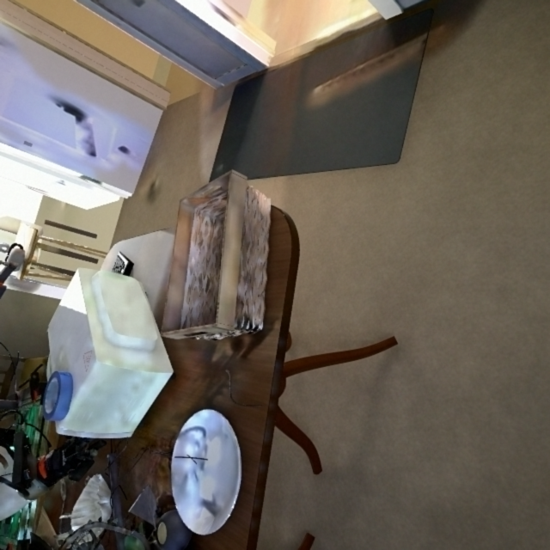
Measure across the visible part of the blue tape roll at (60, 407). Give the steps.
True size ≈ 10.6 cm
Edges: (53, 420), (62, 371)
Apparent size = √((62 − 53)² + (420 − 371)²) = 50 px
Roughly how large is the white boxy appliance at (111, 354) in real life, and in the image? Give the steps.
True size ≈ 40.9 cm
Edges: (109, 438), (113, 272)
Apparent size = √((113 − 109)² + (438 − 272)²) = 166 px
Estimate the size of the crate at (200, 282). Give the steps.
True size ≈ 33.8 cm
Edges: (210, 339), (234, 171)
Apparent size = √((234 − 210)² + (339 − 171)²) = 170 px
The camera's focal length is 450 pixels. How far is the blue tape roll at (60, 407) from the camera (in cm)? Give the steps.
Distance from the camera = focal length × true size / apparent size = 450 × 10.6 / 50 = 95.4 cm
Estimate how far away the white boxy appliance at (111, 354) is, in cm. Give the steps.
Distance from the camera = focal length × true size / apparent size = 450 × 40.9 / 166 = 110.9 cm
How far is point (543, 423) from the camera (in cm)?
116.0
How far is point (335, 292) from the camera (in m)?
1.786
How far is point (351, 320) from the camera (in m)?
1.696
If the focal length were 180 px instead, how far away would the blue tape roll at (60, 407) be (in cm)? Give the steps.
Distance from the camera = focal length × true size / apparent size = 180 × 10.6 / 50 = 38.2 cm
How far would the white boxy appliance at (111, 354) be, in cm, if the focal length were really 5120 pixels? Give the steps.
Distance from the camera = focal length × true size / apparent size = 5120 × 40.9 / 166 = 1261.5 cm
